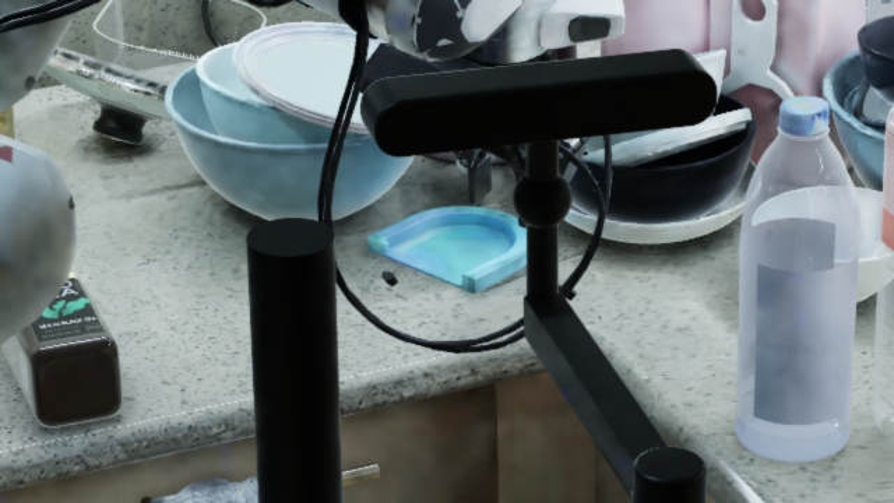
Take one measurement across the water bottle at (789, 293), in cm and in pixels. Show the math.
Physical span ≈ 7.9 cm
Edge pixels: (739, 292), (855, 296)
Apparent span = √((855 − 739)² + (296 − 292)²) = 116 px
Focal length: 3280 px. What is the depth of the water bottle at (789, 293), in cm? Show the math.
Distance = focal length × physical span / apparent span = 3280 × 7.9 / 116 = 223.4 cm
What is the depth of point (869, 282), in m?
2.430
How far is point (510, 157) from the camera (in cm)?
229.6
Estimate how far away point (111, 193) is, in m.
2.664
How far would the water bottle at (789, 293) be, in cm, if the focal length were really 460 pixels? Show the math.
Distance = focal length × physical span / apparent span = 460 × 7.9 / 116 = 31.3 cm
